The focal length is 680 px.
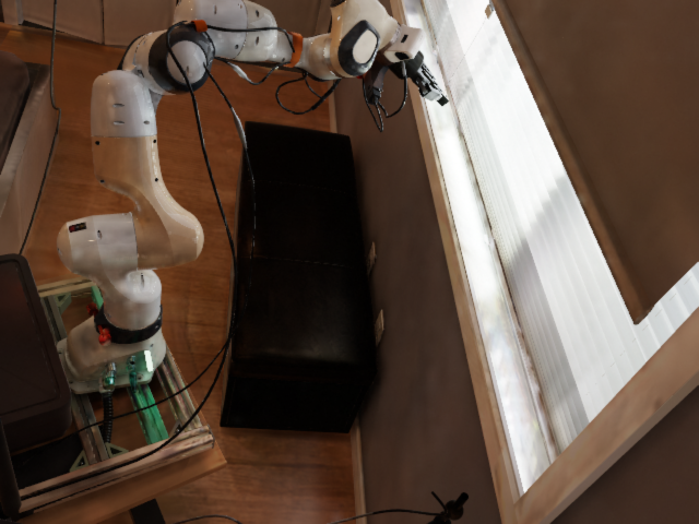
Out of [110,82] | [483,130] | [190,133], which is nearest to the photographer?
[110,82]

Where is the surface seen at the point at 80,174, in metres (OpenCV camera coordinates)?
(-1.167, -0.381, 2.929)

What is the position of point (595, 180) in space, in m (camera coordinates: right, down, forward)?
(0.348, -0.115, 0.953)

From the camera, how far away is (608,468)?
3.001 ft

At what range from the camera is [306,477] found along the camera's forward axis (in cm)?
220.8

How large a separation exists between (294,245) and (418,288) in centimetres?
61.5

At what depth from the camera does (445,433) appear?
1514 mm

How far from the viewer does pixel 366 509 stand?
6.837 feet

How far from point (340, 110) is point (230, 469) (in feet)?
6.29

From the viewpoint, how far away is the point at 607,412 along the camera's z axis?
0.90 metres

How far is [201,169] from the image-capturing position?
3127 mm

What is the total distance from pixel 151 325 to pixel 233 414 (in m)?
0.88

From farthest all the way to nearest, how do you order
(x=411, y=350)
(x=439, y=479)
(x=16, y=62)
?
(x=16, y=62)
(x=411, y=350)
(x=439, y=479)

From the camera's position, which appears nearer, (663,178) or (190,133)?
(663,178)

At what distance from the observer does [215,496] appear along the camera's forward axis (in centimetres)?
209.9

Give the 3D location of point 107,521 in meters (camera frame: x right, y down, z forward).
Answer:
(-0.708, 0.759, 1.976)

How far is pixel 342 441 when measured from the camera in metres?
2.33

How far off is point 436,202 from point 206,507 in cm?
117.3

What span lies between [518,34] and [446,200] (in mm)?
471

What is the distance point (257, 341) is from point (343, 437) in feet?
1.86

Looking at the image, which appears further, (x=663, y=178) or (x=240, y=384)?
(x=240, y=384)

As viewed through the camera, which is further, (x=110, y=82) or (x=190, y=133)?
(x=190, y=133)

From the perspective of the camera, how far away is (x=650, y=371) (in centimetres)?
82.3
